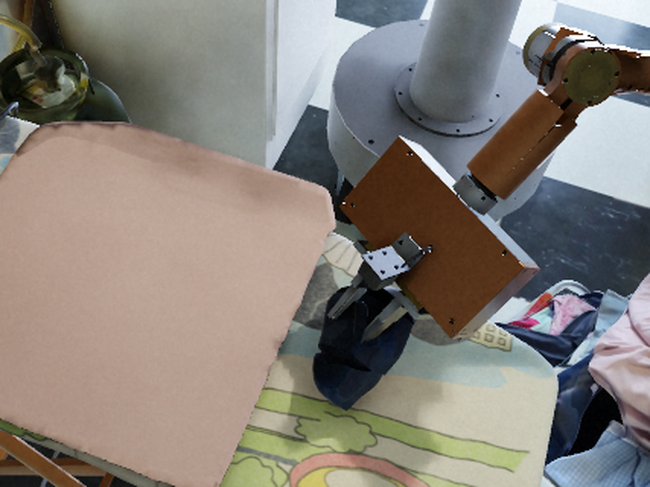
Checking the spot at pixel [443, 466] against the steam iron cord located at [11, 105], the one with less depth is the spot at pixel [443, 466].
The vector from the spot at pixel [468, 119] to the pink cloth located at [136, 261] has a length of 37.7 inches.
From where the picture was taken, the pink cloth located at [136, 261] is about 28.5 inches away.
